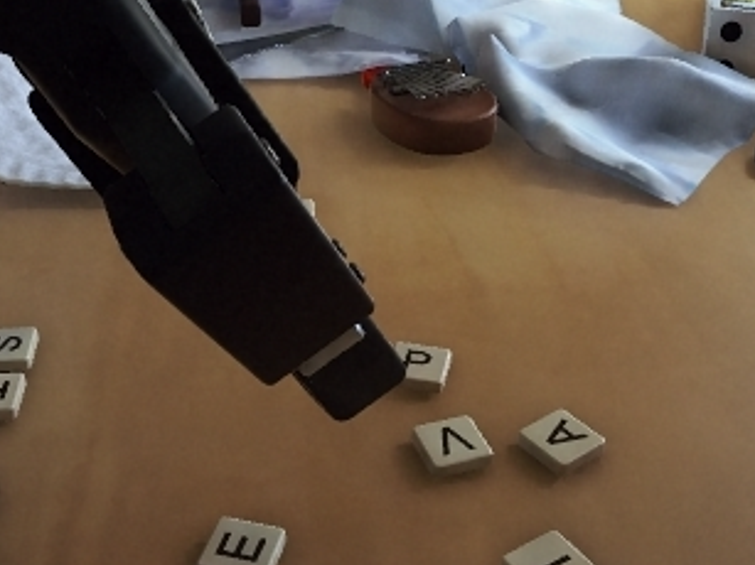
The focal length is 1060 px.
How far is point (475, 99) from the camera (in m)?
0.481
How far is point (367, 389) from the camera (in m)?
0.250
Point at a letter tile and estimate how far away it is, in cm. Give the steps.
Pixel: (559, 431)
Endpoints: (536, 422), (586, 461)
Span in pixels = √((586 − 536)² + (461 − 422)²) = 63 px
Physical span ≈ 1.9 cm
Distance from the camera = focal length × physical span / span in pixels = 1060 × 1.9 / 63 = 32.0 cm
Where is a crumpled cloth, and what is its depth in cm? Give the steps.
Pixel: (638, 94)
Endpoints: (448, 32), (737, 146)
Span in pixels = √((737 − 448)² + (146 − 32)²) = 311 px
Physical span ≈ 15.6 cm
Distance from the camera = focal length × physical span / span in pixels = 1060 × 15.6 / 311 = 53.2 cm
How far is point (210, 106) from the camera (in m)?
0.191
